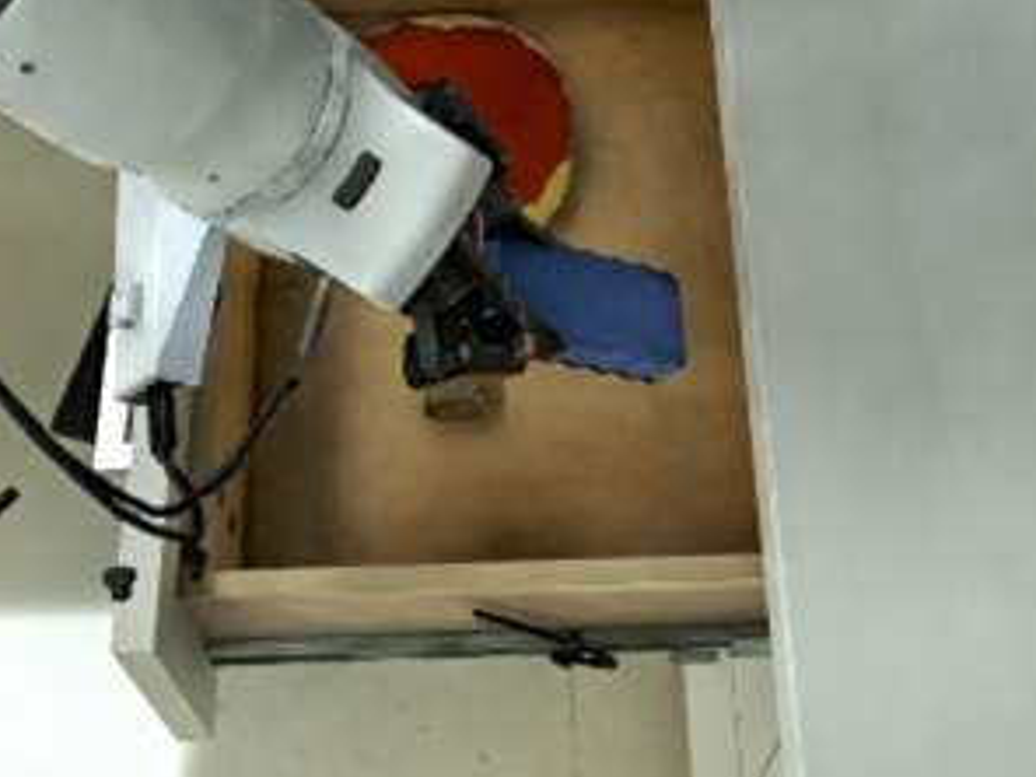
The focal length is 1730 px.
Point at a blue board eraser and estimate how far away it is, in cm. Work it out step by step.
Location: (572, 285)
Opposite edges: (571, 367), (595, 252)
Apparent span = √((595 − 571)² + (367 − 252)²) = 117 px
Physical span ≈ 5.6 cm
Distance = focal length × physical span ÷ apparent span = 1730 × 5.6 ÷ 117 = 82.8 cm
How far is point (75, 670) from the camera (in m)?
1.52
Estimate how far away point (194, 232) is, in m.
0.67
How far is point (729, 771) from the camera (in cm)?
111.7
